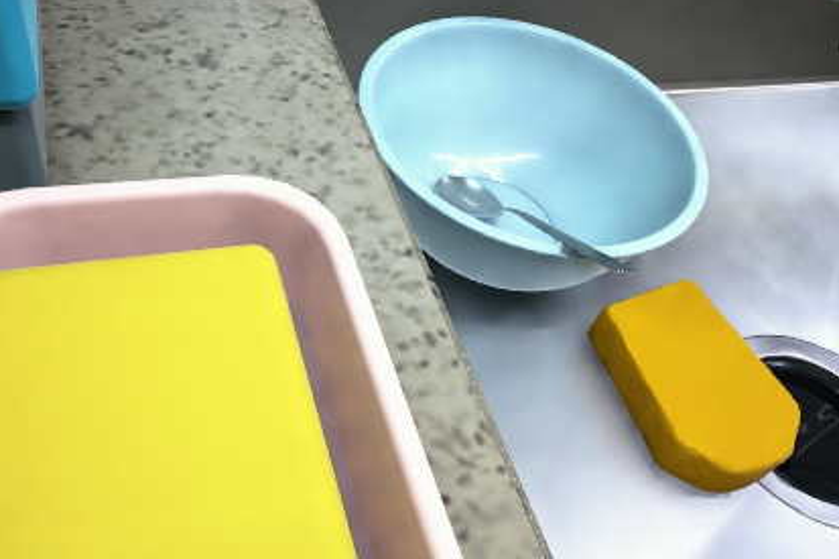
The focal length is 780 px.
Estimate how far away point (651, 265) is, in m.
0.467
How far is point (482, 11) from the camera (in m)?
0.482
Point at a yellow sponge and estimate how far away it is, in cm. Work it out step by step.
Location: (703, 444)
Edge pixels: (646, 292), (755, 483)
Apparent size = √((755 − 646)² + (483 − 292)²) = 220 px
Physical size ≈ 10.6 cm
Distance from the camera = focal length × physical size ÷ apparent size = 780 × 10.6 ÷ 220 = 37.6 cm
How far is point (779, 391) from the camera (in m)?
0.386
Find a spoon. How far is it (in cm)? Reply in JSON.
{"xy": [464, 194], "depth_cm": 46.8}
